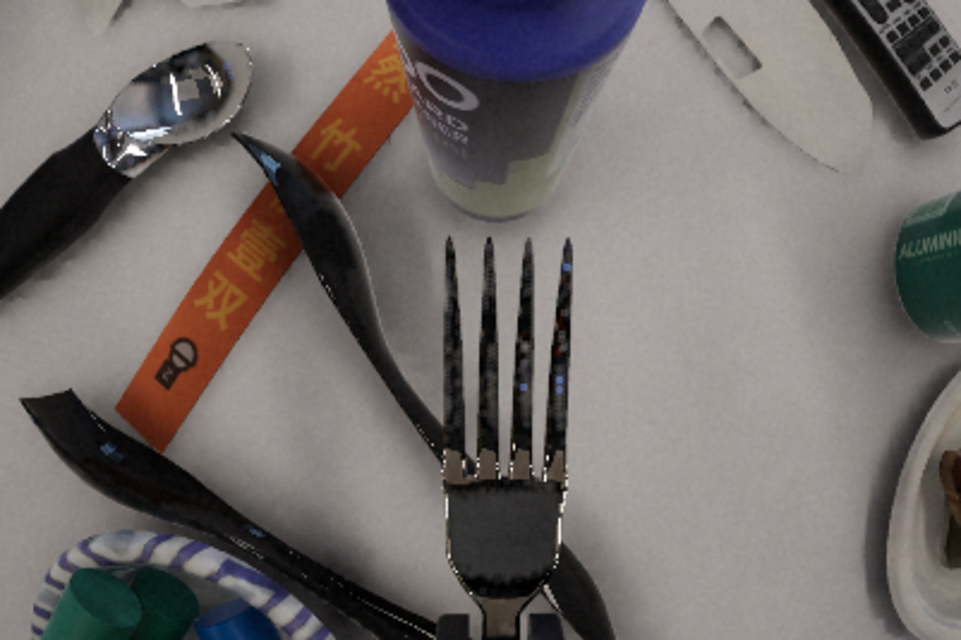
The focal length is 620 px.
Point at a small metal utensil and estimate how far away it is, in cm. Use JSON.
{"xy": [511, 550], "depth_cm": 10.7}
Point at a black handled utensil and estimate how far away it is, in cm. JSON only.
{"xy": [152, 106], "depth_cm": 22.8}
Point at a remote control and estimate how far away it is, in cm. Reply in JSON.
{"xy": [931, 58], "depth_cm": 22.1}
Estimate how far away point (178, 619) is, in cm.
18.4
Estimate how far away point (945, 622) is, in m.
0.191
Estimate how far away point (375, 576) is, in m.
0.214
